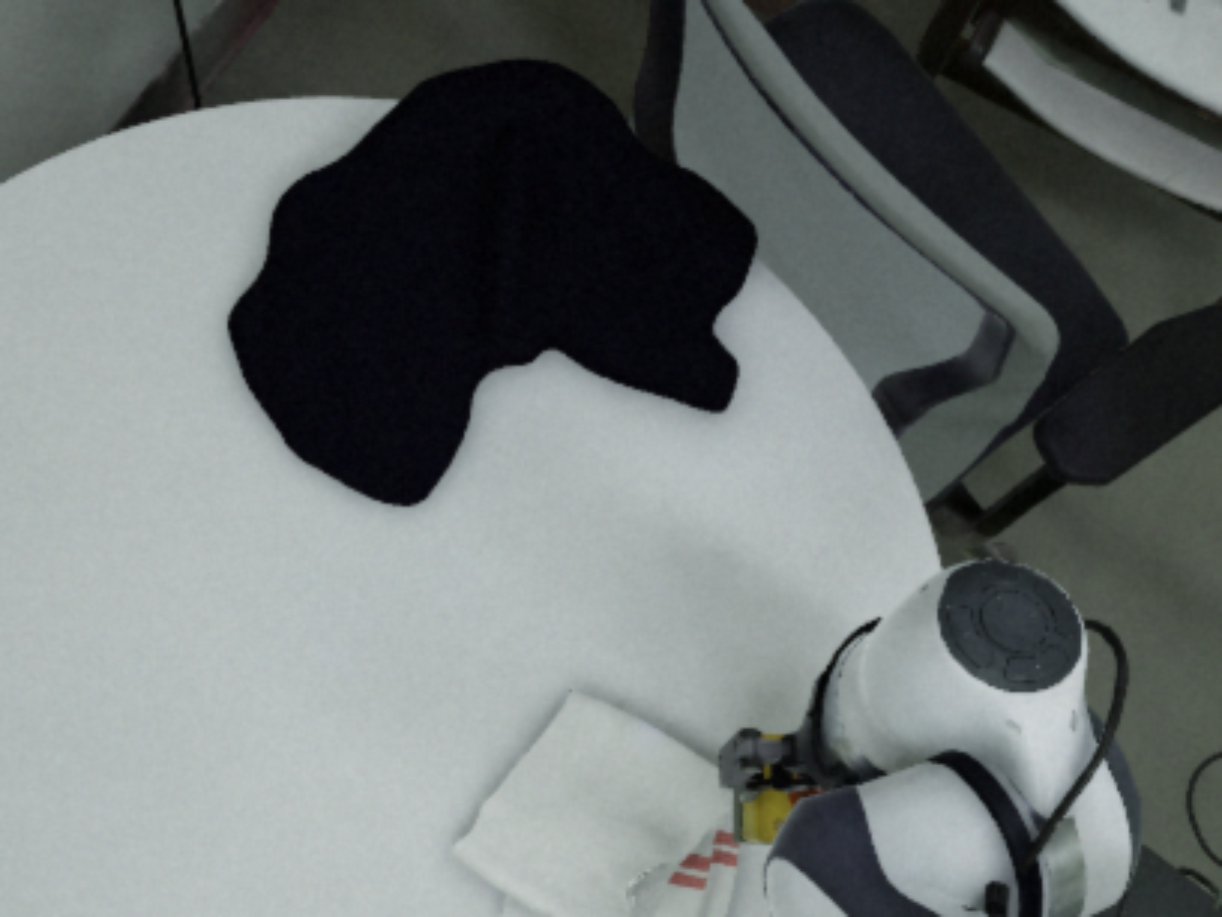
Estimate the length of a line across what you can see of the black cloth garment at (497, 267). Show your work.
Actual size ≈ 38.7 cm
Opposite edges: (234, 348), (727, 198)
Size in the image = √((727 − 234)² + (348 − 198)²) = 515 px
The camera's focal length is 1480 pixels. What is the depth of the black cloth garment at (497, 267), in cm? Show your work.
Depth = focal length × actual size / size in the image = 1480 × 38.7 / 515 = 111.2 cm
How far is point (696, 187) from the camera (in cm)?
114.6
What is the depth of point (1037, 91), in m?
1.625
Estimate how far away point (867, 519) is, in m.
1.182
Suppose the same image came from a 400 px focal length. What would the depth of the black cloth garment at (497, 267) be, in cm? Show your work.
Depth = focal length × actual size / size in the image = 400 × 38.7 / 515 = 30.1 cm
